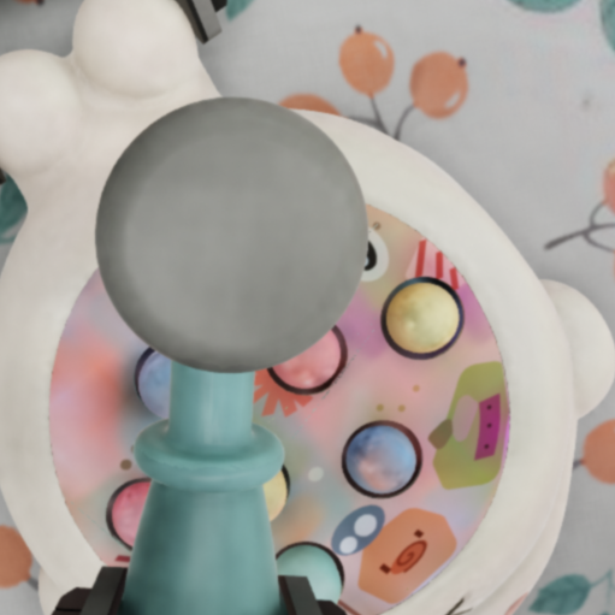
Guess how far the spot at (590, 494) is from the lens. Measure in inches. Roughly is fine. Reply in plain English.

From the lens, the spot at (590, 494) is about 11 inches away.

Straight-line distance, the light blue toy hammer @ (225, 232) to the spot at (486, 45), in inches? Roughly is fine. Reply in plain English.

As the crow flies, the light blue toy hammer @ (225, 232) to the spot at (486, 45) is 8 inches.

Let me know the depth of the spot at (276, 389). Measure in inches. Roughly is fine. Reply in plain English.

The camera is separated from the spot at (276, 389) by 8 inches.

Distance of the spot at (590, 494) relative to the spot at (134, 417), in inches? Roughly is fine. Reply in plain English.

The direct distance between the spot at (134, 417) and the spot at (590, 494) works out to 7 inches.

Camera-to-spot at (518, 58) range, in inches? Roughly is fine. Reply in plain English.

The spot at (518, 58) is at a depth of 10 inches.

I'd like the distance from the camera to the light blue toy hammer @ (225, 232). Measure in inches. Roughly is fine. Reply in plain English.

The light blue toy hammer @ (225, 232) has a depth from the camera of 3 inches.

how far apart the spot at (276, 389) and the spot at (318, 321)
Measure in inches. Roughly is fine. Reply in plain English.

Measured point to point, the spot at (276, 389) and the spot at (318, 321) are 5 inches apart.

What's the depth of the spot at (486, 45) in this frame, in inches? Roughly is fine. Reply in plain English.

From the viewpoint of this photo, the spot at (486, 45) is 10 inches away.

